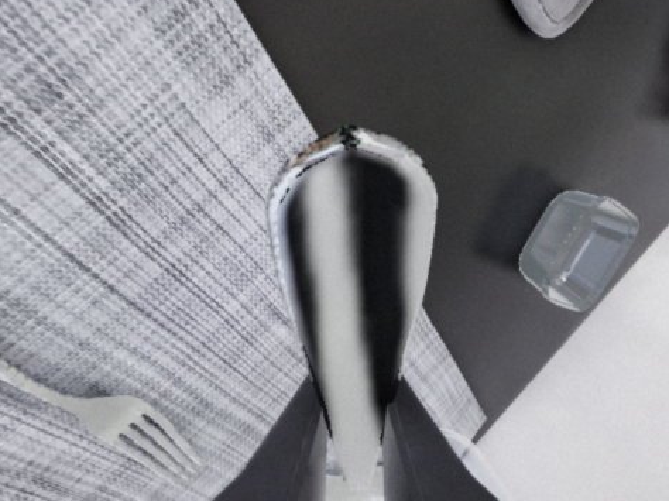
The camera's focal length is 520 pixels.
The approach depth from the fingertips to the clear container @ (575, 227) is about 0.254 meters.
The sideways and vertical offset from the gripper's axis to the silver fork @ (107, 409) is 0.107 meters left and 0.066 meters down.
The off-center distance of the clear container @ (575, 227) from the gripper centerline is 0.141 meters right.
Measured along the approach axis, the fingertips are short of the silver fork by 0.138 meters.
